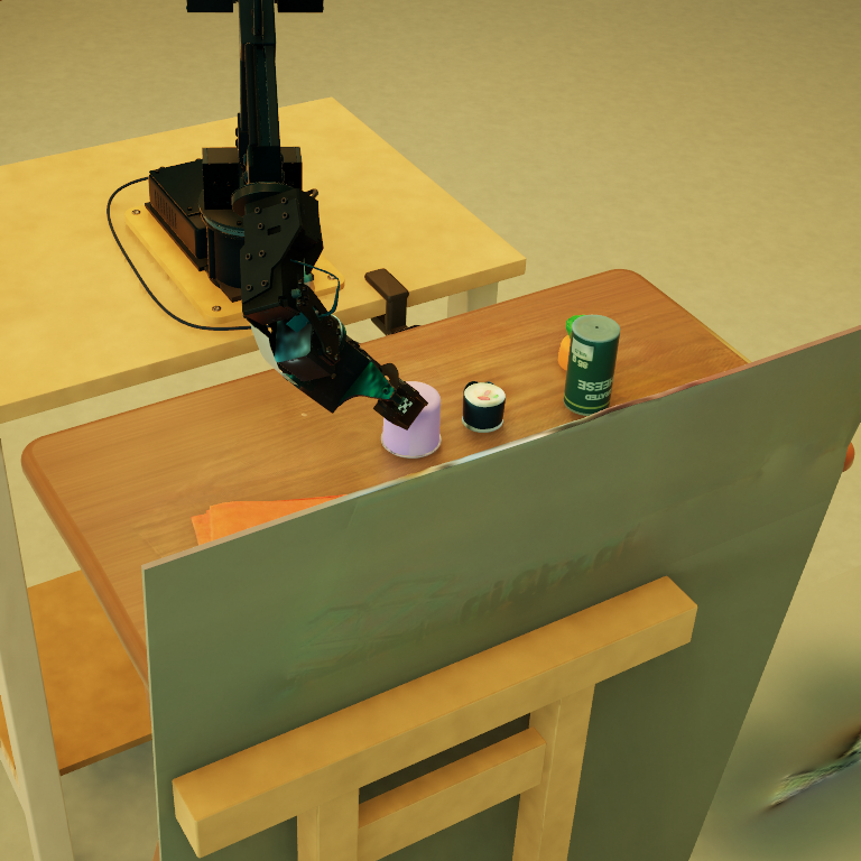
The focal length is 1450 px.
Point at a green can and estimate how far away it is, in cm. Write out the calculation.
Pixel: (588, 332)
Endpoints: (567, 362), (615, 368)
Span in pixels = √((615 - 567)² + (368 - 362)²) = 48 px
Real span ≈ 4.0 cm
Distance from the camera = focal length · real span / span in pixels = 1450 · 4.0 / 48 = 120.8 cm
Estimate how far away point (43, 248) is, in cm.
142.3
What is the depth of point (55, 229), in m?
1.453
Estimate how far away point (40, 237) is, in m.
1.440
